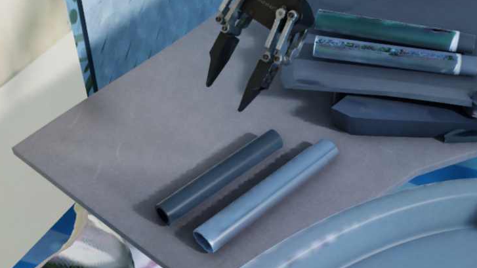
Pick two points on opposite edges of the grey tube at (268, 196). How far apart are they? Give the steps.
Physical size: about 3.1 cm
Endpoints: (258, 183), (274, 205)
Size in the image = sqrt((274 - 258)^2 + (205 - 183)^2) = 27 px
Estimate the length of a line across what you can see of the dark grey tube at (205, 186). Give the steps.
Physical size: about 17.3 cm
Endpoints: (159, 217), (280, 136)
Size in the image = sqrt((280 - 159)^2 + (217 - 136)^2) = 146 px
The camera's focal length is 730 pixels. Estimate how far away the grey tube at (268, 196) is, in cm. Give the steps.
Depth = focal length * physical size / size in the image = 730 * 3.1 / 27 = 83.8 cm
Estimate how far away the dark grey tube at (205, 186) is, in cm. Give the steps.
Depth = focal length * physical size / size in the image = 730 * 17.3 / 146 = 86.5 cm
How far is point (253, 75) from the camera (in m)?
0.73
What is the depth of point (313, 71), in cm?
91.2
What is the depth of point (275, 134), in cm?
87.1
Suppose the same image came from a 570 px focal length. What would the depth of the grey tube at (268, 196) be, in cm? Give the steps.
Depth = focal length * physical size / size in the image = 570 * 3.1 / 27 = 65.4 cm
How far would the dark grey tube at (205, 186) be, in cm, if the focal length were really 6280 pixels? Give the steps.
Depth = focal length * physical size / size in the image = 6280 * 17.3 / 146 = 744.1 cm
